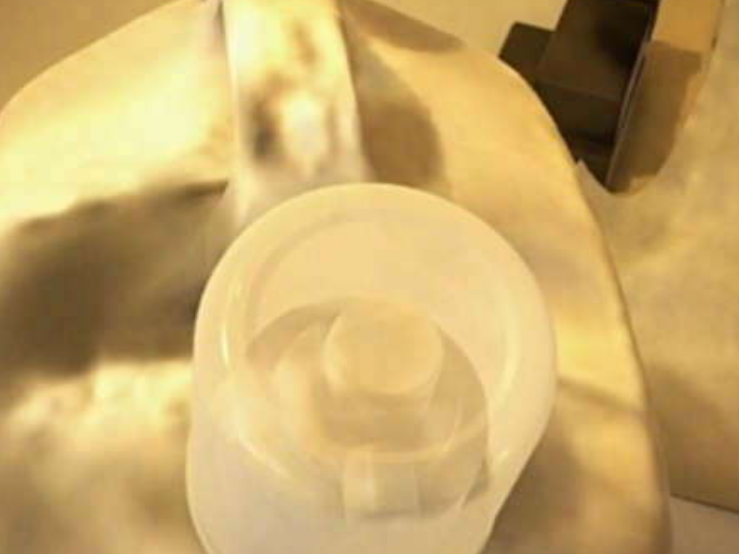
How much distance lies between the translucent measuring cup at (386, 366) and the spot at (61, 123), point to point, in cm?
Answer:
16.5
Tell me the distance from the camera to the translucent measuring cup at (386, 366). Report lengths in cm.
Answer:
21.9
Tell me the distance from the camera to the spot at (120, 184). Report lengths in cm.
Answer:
32.7
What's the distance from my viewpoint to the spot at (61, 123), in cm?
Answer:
35.1
